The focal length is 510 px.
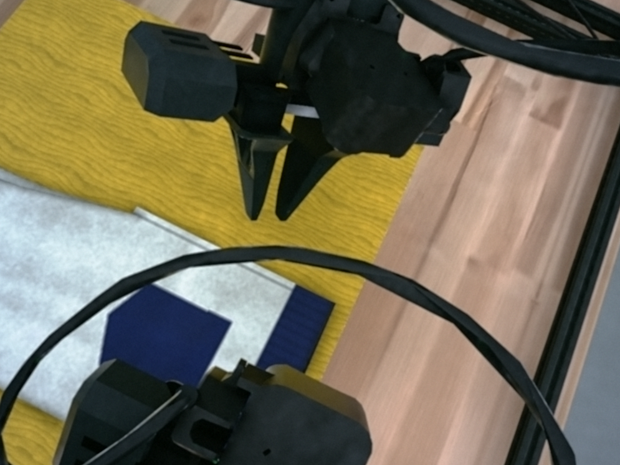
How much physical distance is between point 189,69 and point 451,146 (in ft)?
1.296

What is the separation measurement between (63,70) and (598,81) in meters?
0.426

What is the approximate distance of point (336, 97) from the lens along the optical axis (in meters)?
0.224

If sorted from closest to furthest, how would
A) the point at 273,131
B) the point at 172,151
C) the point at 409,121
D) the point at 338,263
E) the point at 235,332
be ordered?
the point at 338,263, the point at 409,121, the point at 273,131, the point at 235,332, the point at 172,151

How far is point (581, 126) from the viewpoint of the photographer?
586 millimetres

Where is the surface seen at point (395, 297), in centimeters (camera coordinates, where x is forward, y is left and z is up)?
(50.3, -8.4, -6.3)

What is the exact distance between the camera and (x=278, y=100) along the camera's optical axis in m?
0.259

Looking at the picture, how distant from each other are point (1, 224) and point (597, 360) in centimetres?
148.6

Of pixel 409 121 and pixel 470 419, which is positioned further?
pixel 470 419

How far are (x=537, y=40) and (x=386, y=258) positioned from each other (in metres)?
0.318

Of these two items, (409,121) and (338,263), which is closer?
(338,263)

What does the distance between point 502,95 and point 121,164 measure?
42.4cm

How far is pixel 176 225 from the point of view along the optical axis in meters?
0.395

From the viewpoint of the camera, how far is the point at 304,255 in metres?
0.154

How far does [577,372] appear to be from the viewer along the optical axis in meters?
0.497

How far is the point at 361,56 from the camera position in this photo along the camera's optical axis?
228 mm

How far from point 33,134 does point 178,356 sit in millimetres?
213

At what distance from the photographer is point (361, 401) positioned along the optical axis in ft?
1.541

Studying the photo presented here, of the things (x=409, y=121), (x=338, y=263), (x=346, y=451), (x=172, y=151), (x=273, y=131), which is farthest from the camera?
(x=172, y=151)

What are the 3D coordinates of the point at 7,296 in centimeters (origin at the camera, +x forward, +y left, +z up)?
(35.8, 21.0, -4.4)

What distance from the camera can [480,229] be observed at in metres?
0.534

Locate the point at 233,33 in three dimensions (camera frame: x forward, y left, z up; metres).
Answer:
(0.580, 0.085, 0.223)

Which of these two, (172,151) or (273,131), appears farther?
(172,151)
